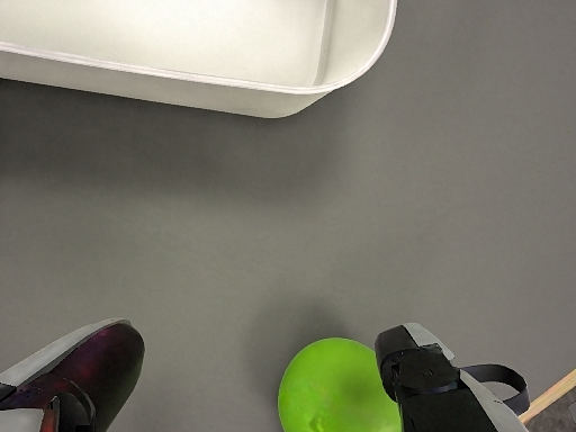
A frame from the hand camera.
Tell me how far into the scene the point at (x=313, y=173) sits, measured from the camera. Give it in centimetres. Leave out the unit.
27.4
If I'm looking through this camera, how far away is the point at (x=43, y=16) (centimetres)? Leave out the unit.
24.3
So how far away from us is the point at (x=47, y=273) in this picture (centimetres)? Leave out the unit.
24.7
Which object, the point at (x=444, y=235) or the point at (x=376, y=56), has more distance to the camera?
point at (x=444, y=235)
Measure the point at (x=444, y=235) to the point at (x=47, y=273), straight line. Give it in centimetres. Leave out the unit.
25.7
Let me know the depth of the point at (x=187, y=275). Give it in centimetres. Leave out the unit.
26.1
